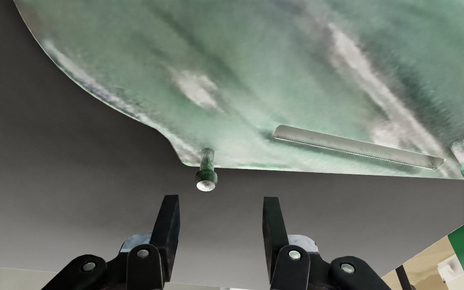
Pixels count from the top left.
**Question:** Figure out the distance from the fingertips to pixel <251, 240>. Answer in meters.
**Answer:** 0.136 meters

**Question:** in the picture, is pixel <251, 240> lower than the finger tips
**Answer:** yes

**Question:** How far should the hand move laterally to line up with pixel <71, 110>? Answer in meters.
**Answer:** left by 0.083 meters

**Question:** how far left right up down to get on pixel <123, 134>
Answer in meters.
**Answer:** left by 0.059 meters / up by 0.026 meters

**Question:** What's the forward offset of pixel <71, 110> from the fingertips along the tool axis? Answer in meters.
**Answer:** 0.032 meters

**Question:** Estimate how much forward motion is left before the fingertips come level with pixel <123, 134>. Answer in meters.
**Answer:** 0.039 meters

